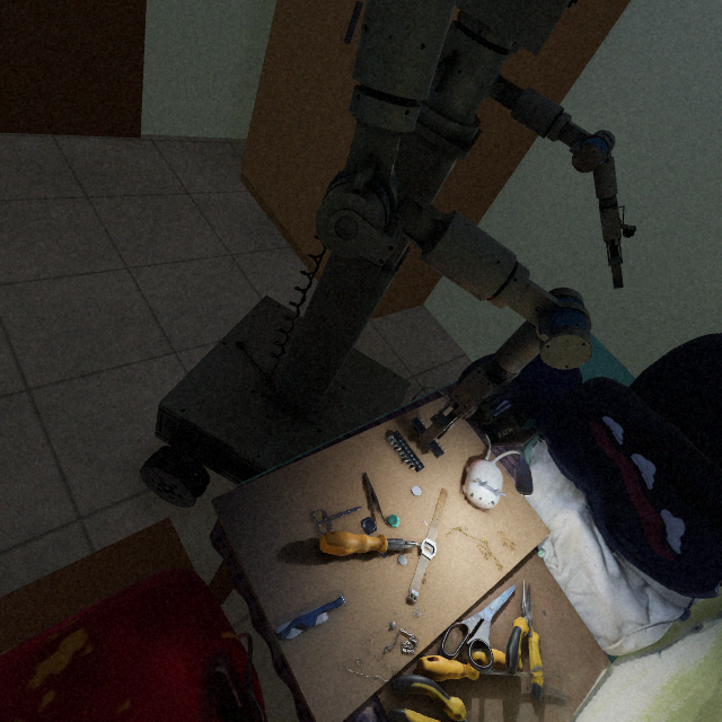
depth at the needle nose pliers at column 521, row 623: 747mm
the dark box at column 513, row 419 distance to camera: 943mm
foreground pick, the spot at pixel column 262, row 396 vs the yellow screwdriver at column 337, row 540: the yellow screwdriver at column 337, row 540
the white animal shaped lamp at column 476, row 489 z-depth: 843mm
